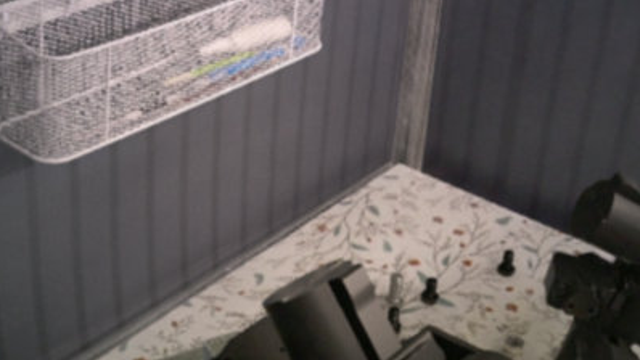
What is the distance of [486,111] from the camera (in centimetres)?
160.6

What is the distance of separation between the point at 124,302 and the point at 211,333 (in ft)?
0.39

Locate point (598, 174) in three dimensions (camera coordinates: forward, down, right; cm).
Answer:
(151.5, -0.8, 40.3)

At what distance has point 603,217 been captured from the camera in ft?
2.94

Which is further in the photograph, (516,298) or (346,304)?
(516,298)

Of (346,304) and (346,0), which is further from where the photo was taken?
(346,0)

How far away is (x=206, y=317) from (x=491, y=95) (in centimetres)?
56.5

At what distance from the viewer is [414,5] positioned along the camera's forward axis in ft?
5.19

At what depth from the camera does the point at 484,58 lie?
156.9cm

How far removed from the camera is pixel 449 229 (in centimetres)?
153.2

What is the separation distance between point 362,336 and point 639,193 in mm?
416

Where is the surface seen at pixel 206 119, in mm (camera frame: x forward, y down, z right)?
(1311, -75, -141)

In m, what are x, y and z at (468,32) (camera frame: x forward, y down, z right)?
(1.571, -0.221, 0.223)

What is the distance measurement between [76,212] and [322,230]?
421 millimetres

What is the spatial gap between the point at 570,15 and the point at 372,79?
312 millimetres

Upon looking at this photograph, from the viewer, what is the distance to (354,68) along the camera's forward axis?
1.54 m

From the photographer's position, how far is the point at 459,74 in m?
1.61

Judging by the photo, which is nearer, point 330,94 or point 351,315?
point 351,315

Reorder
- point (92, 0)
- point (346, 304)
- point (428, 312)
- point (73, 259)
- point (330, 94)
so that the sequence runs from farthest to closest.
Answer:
point (330, 94) > point (428, 312) > point (73, 259) > point (92, 0) > point (346, 304)

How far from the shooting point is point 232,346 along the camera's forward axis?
0.65 m

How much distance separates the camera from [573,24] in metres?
1.45

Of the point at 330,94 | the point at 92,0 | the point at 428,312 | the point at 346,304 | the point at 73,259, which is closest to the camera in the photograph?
the point at 346,304

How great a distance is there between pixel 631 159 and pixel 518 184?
8.01 inches
